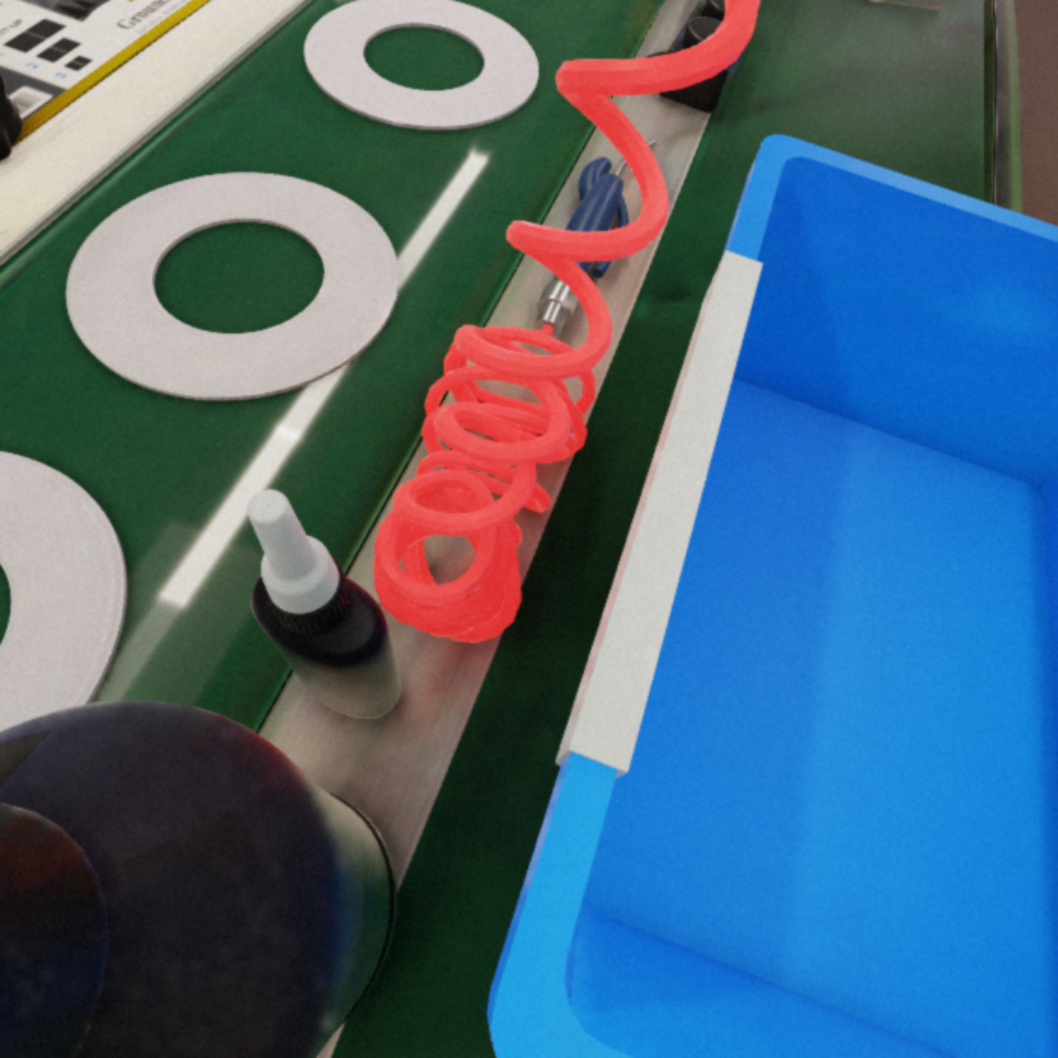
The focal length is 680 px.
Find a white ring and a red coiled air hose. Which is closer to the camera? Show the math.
White ring: pixel (334, 61), depth: about 57.0 cm
Red coiled air hose: pixel (430, 498), depth: about 27.6 cm
Depths: 27.6 < 57.0
Answer: red coiled air hose
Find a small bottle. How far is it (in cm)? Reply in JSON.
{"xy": [346, 636], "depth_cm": 23.3}
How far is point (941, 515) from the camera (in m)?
0.311
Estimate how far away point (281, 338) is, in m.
0.419
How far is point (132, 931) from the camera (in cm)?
9.5
